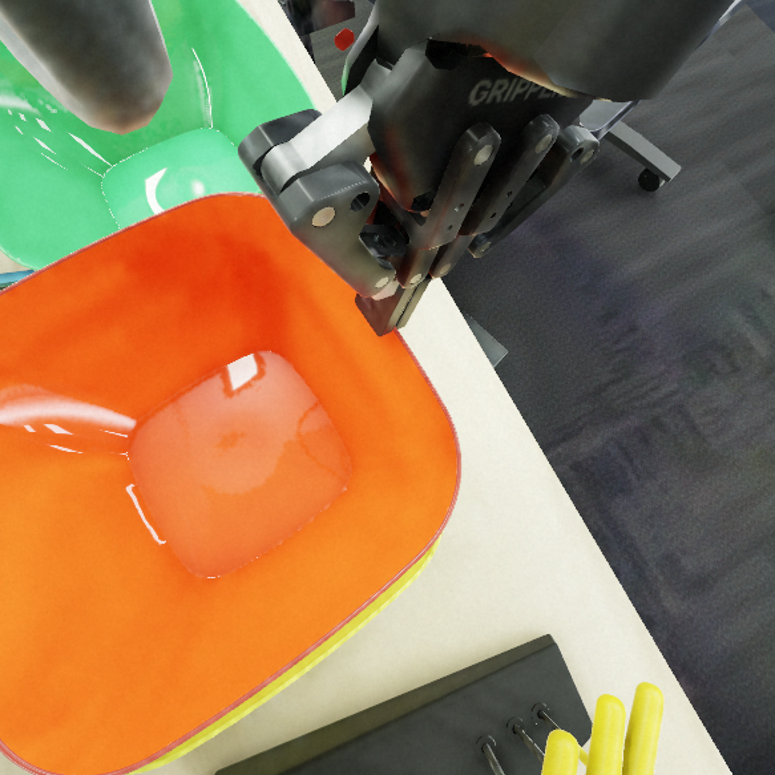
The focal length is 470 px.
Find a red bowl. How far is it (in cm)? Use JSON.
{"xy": [208, 547], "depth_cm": 24.9}
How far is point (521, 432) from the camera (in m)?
0.316
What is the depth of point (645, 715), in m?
0.169
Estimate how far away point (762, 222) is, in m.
1.464
